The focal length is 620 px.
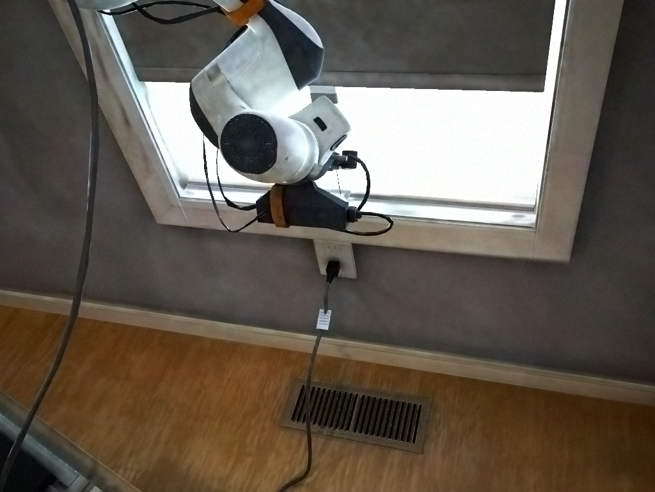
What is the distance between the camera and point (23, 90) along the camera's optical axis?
3.760 ft

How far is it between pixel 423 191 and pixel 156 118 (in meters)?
0.50

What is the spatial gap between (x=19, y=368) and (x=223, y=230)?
792 millimetres

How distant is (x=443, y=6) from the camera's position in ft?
2.65

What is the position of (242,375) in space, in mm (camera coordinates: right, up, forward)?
(-212, -322, 1539)

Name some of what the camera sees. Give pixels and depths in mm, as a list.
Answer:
- power cord (323,319): 1223 mm

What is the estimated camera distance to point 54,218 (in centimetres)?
143.6

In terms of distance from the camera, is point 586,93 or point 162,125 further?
point 162,125

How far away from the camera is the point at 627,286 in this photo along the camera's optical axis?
1106 mm

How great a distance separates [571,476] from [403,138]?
78.2 cm

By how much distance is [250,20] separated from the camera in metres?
0.71

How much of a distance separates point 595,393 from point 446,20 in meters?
0.92

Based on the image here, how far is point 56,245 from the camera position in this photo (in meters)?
1.52

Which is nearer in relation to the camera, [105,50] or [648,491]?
[105,50]

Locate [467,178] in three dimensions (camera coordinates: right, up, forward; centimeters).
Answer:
(23.9, 11.6, 106.0)

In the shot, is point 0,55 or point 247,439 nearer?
point 0,55

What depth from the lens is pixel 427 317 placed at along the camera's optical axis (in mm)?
1333

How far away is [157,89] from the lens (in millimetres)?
1083
